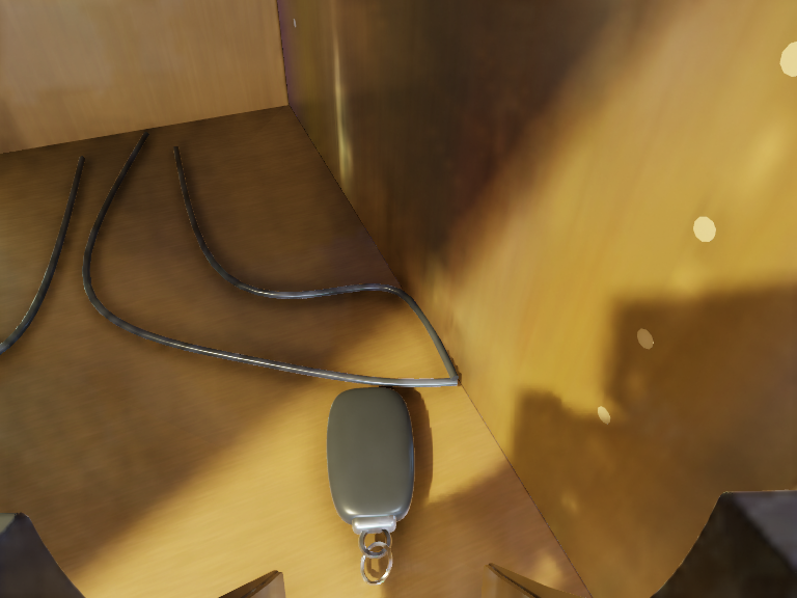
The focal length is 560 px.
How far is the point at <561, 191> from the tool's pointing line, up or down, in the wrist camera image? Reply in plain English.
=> In the gripper's frame, the point at <561, 191> sits relative to its pointing line, up or down, at 0.096 m up.
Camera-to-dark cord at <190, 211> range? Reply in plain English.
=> The dark cord at <190, 211> sits 0.313 m from the camera.
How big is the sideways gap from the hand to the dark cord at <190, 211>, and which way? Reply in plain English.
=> Centering the tool tip on the dark cord at <190, 211> calls for a sideways translation of 0.105 m to the left.
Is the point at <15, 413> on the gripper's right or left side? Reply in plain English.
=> Relative to the end effector, the point at <15, 413> falls on the left.
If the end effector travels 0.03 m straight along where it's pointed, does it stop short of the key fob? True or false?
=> true
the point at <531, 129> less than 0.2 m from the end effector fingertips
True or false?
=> true
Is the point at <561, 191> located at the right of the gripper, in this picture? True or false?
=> true
